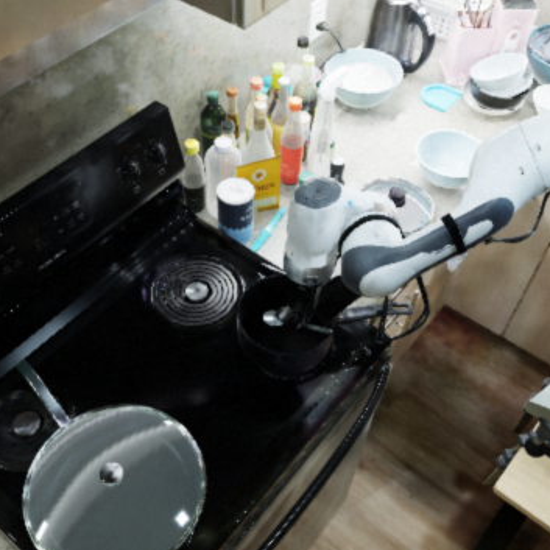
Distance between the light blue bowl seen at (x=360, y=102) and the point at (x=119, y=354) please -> 1.01 metres
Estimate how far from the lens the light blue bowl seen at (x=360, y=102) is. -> 1.90 metres
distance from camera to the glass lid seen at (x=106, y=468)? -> 1.06 metres
